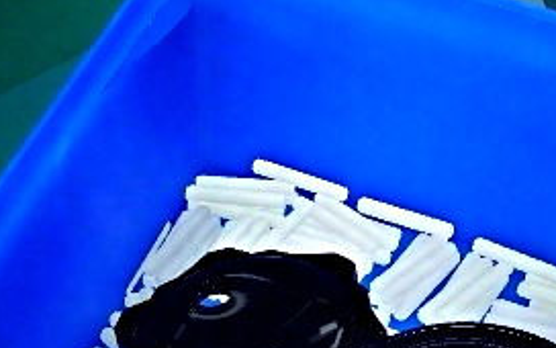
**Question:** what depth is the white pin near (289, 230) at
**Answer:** 43 centimetres

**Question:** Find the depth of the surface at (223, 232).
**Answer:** 44 centimetres

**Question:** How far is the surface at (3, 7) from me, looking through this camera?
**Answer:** 52 centimetres

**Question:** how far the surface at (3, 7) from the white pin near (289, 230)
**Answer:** 12 centimetres

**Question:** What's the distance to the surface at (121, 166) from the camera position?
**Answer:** 41 centimetres

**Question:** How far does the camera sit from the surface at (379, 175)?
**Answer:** 44 centimetres

